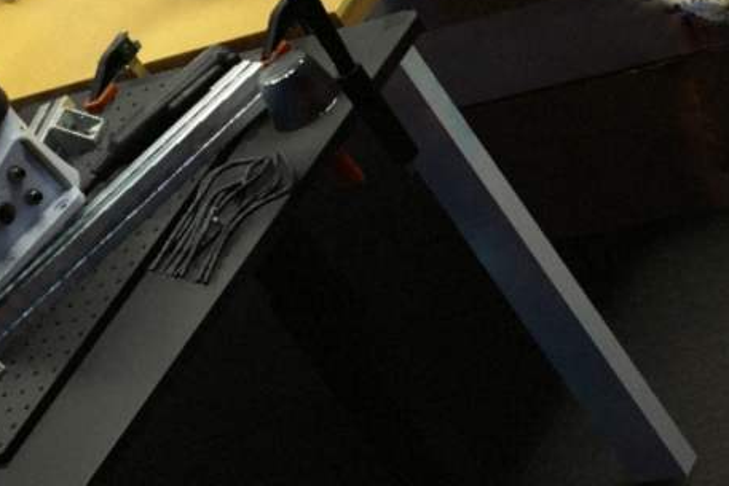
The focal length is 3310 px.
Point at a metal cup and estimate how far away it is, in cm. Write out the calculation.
Position in the image: (315, 94)
Endpoints: (267, 108), (325, 69)
Apparent size = sqrt((325 - 267)^2 + (108 - 69)^2) = 70 px
True size: about 6.9 cm
Depth = focal length * true size / apparent size = 3310 * 6.9 / 70 = 326.3 cm
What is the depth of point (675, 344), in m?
4.034
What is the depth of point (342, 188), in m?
4.927
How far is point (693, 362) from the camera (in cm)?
397.8
